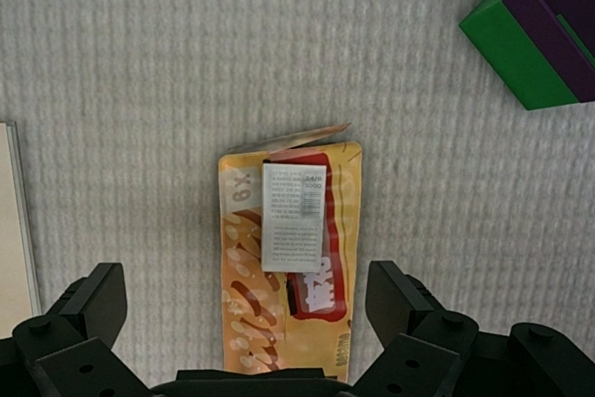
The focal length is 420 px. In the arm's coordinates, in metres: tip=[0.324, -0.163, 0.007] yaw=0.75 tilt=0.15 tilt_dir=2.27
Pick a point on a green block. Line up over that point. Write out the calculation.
Green block: at (533, 82)
Spot straight below the gripper: (244, 239)
Offset right in the image ~ 0.148 m
Offset up in the image ~ 0.081 m
Image right, in the arm's axes = (cos(yaw), sin(yaw)) = (cos(0.75), sin(0.75)) = (0.732, 0.682)
Image up, in the arm's axes = (-sin(yaw), cos(yaw)) = (-0.682, 0.732)
Move = offset right * image right + offset up * image up = 0.148 * (0.732, 0.682) + 0.081 * (-0.682, 0.732) = (0.053, 0.160) m
Goal = tip + move = (0.324, -0.163) + (0.053, 0.160) = (0.377, -0.003) m
Length of the move = sqrt(0.053**2 + 0.160**2) = 0.169 m
Lined up already (within 0.02 m)? 0.169 >= 0.02, so no
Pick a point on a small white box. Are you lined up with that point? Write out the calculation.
Small white box: at (283, 192)
Spot straight below the gripper: (244, 239)
Offset right in the image ~ 0.020 m
Offset up in the image ~ 0.025 m
Image right, in the arm's axes = (cos(yaw), sin(yaw)) = (cos(0.75), sin(0.75)) = (0.732, 0.682)
Image up, in the arm's axes = (-sin(yaw), cos(yaw)) = (-0.682, 0.732)
Move = offset right * image right + offset up * image up = 0.020 * (0.732, 0.682) + 0.025 * (-0.682, 0.732) = (-0.002, 0.032) m
Goal = tip + move = (0.324, -0.163) + (-0.002, 0.032) = (0.322, -0.131) m
Length of the move = sqrt((-0.002)**2 + 0.032**2) = 0.032 m
Lined up (within 0.02 m)? 0.032 >= 0.02, so no
